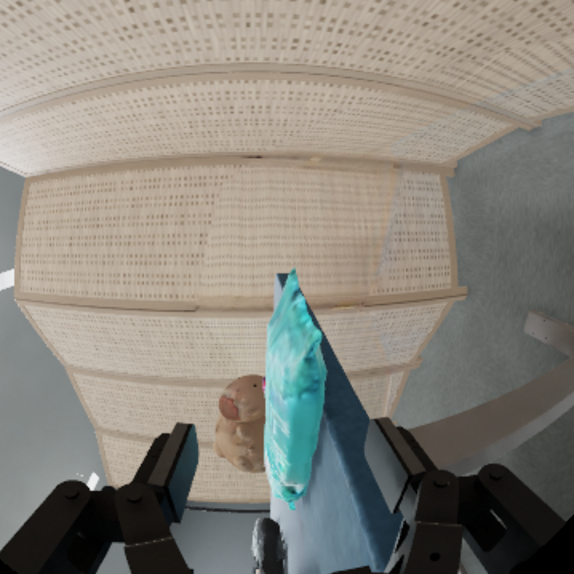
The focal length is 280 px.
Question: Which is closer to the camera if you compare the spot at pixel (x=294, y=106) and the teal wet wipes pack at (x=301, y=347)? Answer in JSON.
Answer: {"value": "teal wet wipes pack at (x=301, y=347)"}

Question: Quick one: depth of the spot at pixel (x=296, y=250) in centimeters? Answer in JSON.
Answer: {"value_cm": 85.3}

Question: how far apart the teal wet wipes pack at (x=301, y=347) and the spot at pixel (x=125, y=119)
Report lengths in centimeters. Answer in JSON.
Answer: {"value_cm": 67.8}

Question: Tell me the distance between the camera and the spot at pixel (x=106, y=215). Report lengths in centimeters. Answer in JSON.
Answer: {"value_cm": 77.5}

